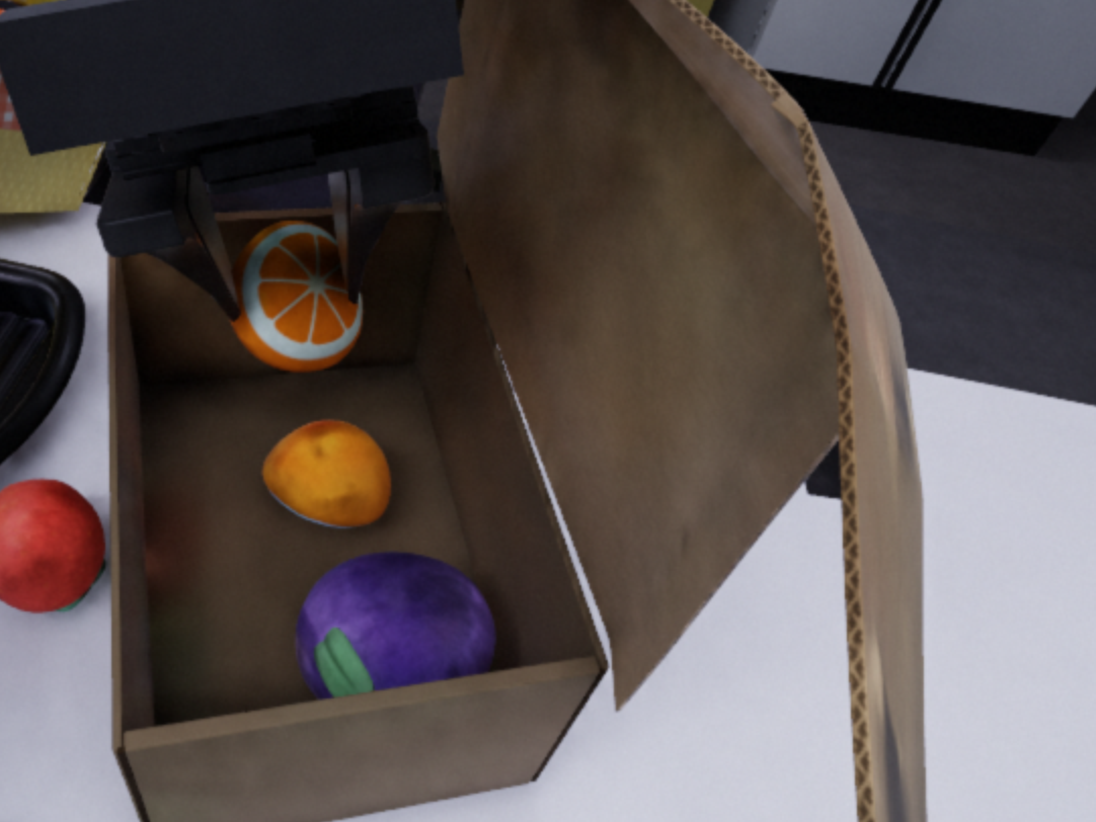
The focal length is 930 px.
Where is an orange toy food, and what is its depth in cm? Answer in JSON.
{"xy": [343, 470], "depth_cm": 41.1}
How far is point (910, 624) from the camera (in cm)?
14.0
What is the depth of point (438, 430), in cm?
47.6
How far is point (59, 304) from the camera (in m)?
0.474
